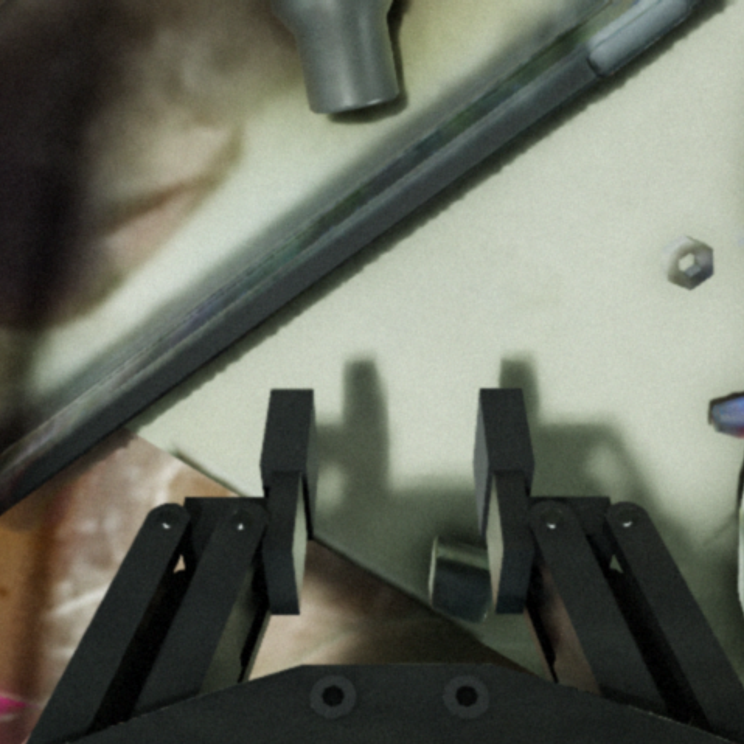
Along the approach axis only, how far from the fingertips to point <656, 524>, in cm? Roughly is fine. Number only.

3

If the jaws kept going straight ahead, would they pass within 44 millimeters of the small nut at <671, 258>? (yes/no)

No.

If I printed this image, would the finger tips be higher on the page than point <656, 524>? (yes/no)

Yes.

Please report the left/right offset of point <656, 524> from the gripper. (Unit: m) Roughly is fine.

0.06 to the right

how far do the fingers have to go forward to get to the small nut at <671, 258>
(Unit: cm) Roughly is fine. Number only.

5

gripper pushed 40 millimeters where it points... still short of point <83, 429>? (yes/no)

No.

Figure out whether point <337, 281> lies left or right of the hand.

left

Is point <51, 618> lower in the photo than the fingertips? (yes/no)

Yes.

